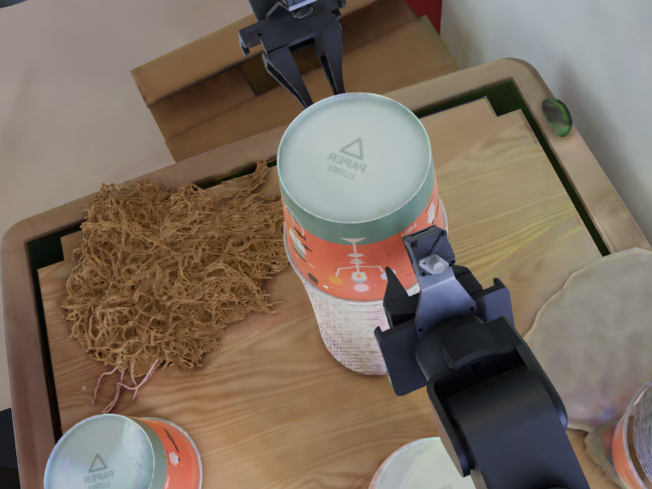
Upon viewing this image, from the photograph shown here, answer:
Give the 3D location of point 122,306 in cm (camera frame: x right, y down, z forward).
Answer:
(-28.8, 8.7, 98.1)

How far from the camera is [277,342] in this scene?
3.211 feet

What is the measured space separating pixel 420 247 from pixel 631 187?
0.77 m

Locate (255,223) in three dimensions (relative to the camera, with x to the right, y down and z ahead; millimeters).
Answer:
(-105, -32, 1024)

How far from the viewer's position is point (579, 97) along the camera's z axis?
1.14 metres

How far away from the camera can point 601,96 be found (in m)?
1.06

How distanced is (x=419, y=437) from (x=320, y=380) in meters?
0.15

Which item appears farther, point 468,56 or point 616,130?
point 468,56

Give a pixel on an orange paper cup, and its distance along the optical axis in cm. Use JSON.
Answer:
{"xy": [130, 476], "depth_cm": 80.1}

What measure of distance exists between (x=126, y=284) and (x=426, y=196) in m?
0.57

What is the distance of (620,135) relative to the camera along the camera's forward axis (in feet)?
3.43

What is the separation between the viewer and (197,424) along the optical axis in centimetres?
94.5

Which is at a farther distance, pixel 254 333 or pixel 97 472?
pixel 254 333

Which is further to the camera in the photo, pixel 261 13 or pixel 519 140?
pixel 519 140

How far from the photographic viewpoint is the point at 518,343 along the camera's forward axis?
0.45m

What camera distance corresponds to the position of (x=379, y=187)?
0.56 m

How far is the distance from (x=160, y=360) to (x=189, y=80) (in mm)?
739

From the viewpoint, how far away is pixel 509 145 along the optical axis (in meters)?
1.06
